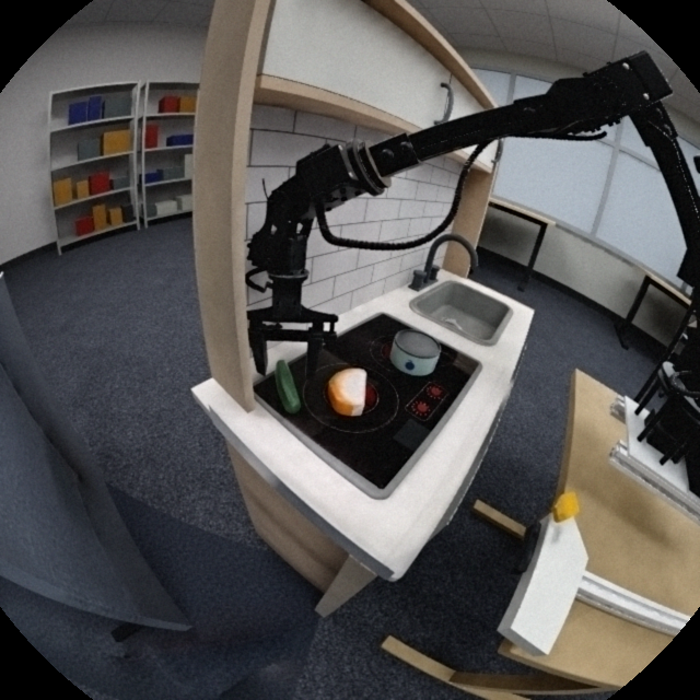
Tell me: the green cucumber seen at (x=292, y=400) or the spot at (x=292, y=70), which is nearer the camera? spot at (x=292, y=70)
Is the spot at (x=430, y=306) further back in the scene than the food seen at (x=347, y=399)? Yep.
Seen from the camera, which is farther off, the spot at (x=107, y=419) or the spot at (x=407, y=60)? spot at (x=107, y=419)
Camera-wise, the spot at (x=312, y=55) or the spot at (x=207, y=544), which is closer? spot at (x=312, y=55)
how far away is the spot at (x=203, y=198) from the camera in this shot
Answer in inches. 7.8
